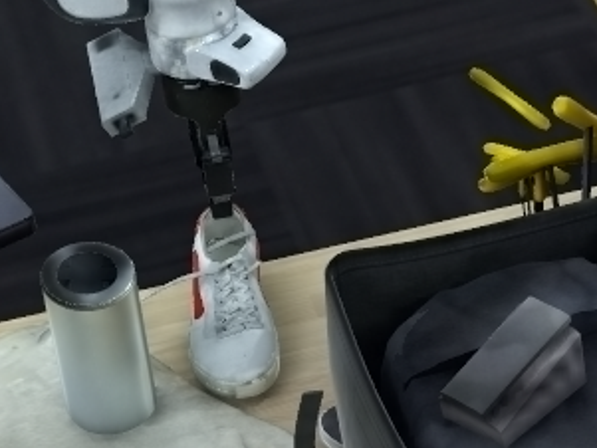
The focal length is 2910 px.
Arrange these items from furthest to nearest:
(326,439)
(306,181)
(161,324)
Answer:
(306,181) > (161,324) > (326,439)

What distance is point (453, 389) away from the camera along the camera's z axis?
7.269 ft

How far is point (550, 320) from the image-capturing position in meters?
2.231

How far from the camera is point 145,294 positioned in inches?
114.01

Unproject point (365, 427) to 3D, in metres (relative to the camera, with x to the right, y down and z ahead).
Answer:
(0.054, 0.162, 2.314)

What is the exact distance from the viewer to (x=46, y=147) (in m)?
4.666

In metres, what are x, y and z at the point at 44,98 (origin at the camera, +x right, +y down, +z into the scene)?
(-0.418, -0.207, 4.784)

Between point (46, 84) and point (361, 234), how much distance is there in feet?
2.346

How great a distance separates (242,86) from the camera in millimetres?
2705

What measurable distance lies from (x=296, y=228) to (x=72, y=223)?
1.163 feet

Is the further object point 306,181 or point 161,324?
point 306,181

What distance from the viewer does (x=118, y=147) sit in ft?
15.237

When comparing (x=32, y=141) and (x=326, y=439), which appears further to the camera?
(x=32, y=141)

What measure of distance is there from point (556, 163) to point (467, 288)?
1.114ft

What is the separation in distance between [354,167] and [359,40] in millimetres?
363

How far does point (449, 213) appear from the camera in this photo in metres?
4.406

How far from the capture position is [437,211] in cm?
441.3
